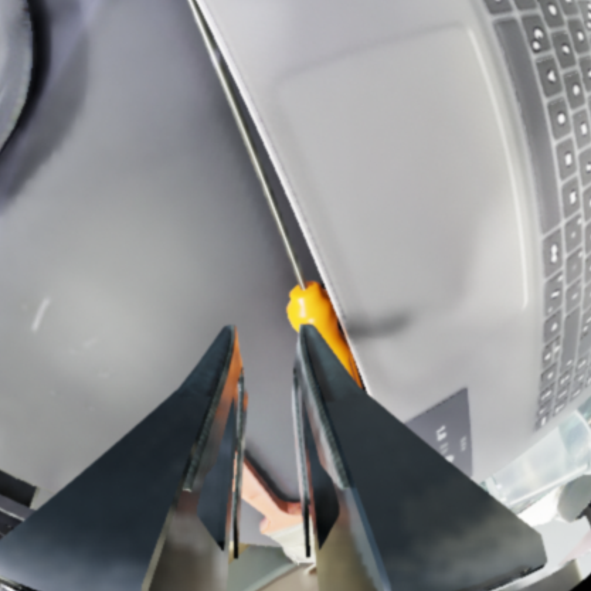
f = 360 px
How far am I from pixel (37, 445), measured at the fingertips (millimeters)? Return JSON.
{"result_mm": 168}
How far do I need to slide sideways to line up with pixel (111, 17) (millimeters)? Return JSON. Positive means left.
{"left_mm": 55}
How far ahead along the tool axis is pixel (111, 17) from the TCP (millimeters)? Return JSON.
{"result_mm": 60}
